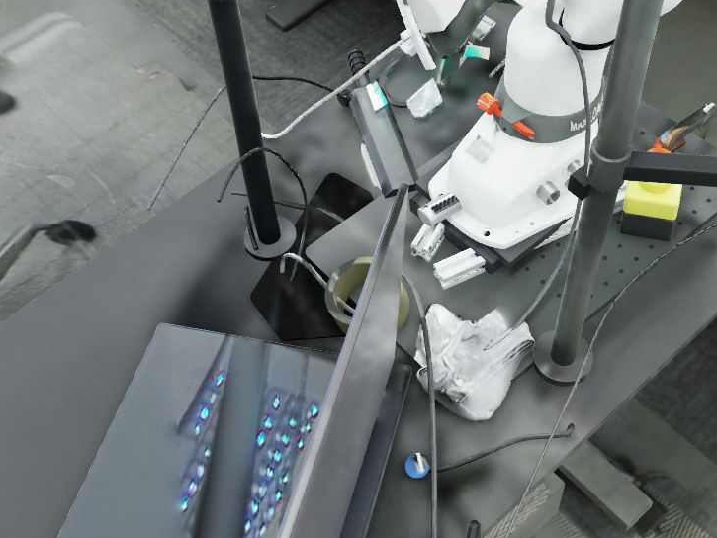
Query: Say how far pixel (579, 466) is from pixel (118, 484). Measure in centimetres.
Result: 106
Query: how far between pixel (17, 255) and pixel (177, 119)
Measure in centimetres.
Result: 54
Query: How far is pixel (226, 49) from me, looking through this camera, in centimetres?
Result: 100
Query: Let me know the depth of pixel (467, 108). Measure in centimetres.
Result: 140
